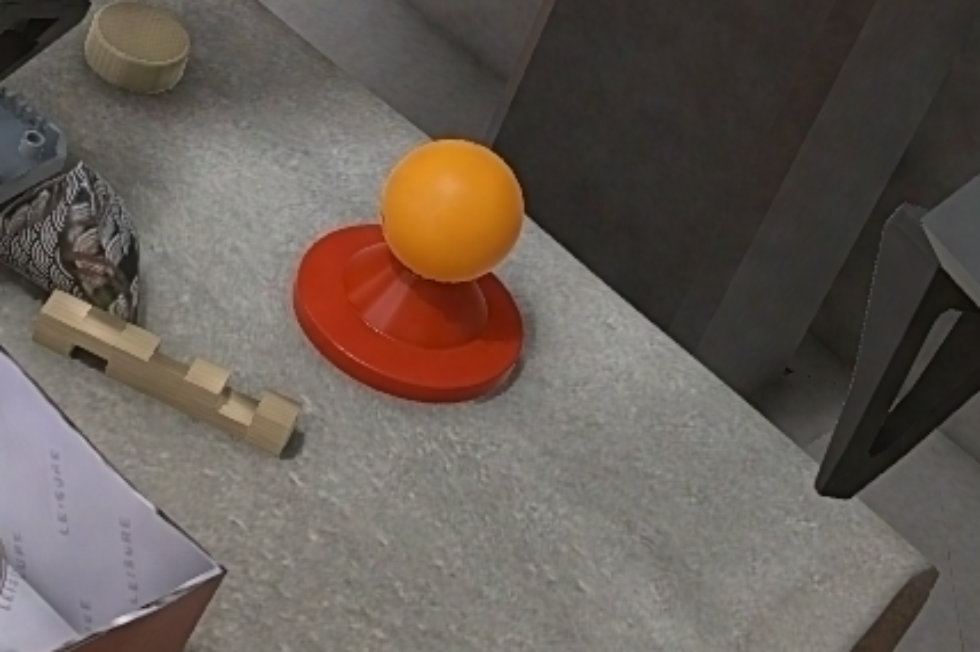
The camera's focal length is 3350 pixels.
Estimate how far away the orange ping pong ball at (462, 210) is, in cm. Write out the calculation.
Actual size: about 4.1 cm
Endpoints: (380, 210), (523, 210)
Size in pixels = 523 - 380 = 143 px
Depth = focal length * actual size / size in pixels = 3350 * 4.1 / 143 = 96.0 cm
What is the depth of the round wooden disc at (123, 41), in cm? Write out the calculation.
Actual size: about 3.2 cm
Endpoints: (89, 30), (185, 62)
Size in pixels = sqrt((185 - 89)^2 + (62 - 30)^2) = 101 px
Depth = focal length * actual size / size in pixels = 3350 * 3.2 / 101 = 106.1 cm
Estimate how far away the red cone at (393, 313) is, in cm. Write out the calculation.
Actual size: about 6.9 cm
Endpoints: (297, 273), (515, 364)
Size in pixels = sqrt((515 - 297)^2 + (364 - 273)^2) = 236 px
Depth = focal length * actual size / size in pixels = 3350 * 6.9 / 236 = 97.9 cm
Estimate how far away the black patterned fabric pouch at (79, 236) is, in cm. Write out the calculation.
Actual size: about 3.5 cm
Endpoints: (46, 290), (109, 188)
Size in pixels = sqrt((109 - 46)^2 + (290 - 188)^2) = 120 px
Depth = focal length * actual size / size in pixels = 3350 * 3.5 / 120 = 97.7 cm
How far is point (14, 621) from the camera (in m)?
0.867
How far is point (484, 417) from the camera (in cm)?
97.7
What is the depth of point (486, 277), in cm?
101.0
